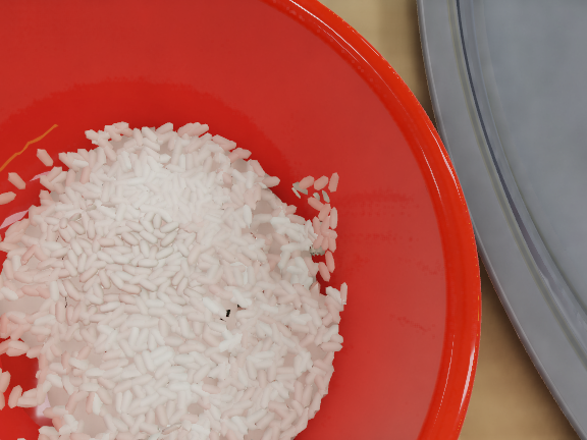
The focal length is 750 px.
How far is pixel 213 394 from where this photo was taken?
0.446ft

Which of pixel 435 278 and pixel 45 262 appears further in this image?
pixel 45 262

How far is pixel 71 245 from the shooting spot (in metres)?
0.14

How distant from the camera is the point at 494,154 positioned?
6.58 inches

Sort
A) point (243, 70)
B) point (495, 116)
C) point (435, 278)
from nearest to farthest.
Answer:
point (435, 278) → point (243, 70) → point (495, 116)

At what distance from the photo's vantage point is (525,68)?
18.4 centimetres

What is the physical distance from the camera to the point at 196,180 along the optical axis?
0.15 meters

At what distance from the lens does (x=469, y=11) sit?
18.3 centimetres

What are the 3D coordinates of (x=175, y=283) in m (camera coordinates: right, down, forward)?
(-0.022, 0.012, 0.141)

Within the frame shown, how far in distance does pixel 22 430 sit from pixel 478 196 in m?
0.10

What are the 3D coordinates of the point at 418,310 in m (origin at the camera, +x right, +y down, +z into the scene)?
(0.020, 0.014, 0.118)

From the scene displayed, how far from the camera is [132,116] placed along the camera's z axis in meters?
0.15

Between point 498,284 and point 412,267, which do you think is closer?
point 412,267

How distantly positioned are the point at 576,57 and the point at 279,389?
114 mm

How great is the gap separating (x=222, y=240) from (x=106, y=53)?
0.133 ft

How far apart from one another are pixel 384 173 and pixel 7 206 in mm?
73

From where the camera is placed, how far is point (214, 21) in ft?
0.43

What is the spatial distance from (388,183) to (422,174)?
0.036ft

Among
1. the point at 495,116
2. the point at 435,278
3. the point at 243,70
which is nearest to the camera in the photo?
the point at 435,278

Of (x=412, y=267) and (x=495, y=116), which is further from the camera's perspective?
(x=495, y=116)

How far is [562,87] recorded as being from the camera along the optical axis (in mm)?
184

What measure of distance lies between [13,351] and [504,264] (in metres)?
0.10

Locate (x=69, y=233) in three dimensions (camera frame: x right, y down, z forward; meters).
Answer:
(-0.043, 0.003, 0.145)
